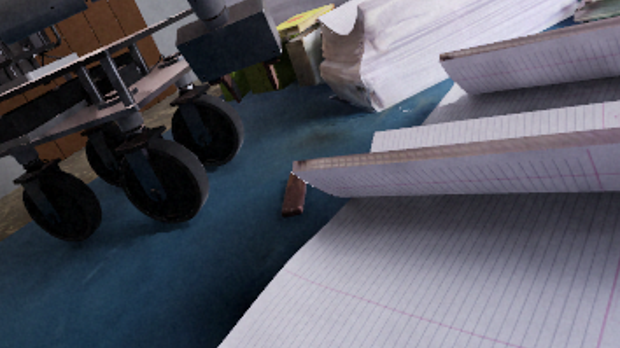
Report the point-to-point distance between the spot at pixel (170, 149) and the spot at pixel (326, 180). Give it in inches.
16.2
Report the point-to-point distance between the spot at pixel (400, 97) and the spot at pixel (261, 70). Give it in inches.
26.1
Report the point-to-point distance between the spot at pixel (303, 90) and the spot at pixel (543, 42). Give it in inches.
37.1
